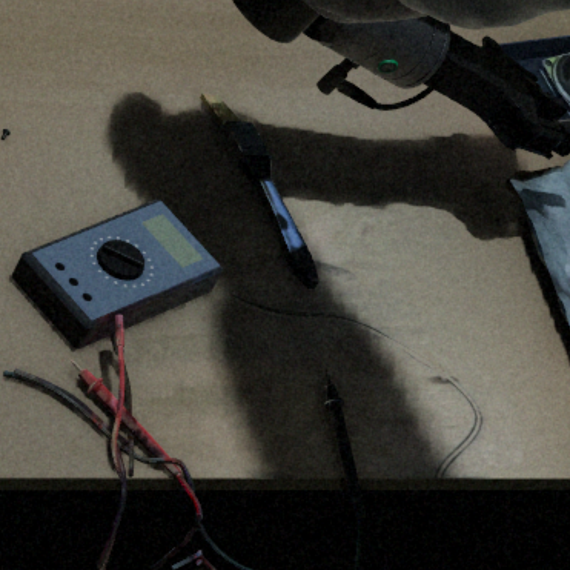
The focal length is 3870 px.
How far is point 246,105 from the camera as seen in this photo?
8.651 ft

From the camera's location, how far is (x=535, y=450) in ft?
8.239

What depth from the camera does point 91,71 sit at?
2.601 m

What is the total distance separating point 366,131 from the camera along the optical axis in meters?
2.665

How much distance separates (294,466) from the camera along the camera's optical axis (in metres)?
2.421

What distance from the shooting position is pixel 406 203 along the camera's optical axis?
8.626 ft

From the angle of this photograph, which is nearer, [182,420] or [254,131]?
[182,420]

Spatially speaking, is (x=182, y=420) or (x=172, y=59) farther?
(x=172, y=59)

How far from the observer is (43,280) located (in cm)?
241.9

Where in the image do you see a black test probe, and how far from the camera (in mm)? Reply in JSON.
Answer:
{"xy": [332, 401], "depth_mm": 2458}

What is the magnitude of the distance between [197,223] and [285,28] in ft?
0.530

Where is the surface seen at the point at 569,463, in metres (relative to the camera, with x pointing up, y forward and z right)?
(-0.116, 2.515, 0.185)

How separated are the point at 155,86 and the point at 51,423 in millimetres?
334

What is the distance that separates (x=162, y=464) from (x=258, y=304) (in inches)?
6.86

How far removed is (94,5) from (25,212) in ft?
0.726

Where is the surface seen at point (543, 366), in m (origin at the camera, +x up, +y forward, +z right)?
(-0.054, 2.569, 0.171)

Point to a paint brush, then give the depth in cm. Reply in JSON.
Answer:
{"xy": [255, 154], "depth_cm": 259.1}

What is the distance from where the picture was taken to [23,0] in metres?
2.624

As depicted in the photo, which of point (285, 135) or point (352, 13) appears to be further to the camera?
point (285, 135)
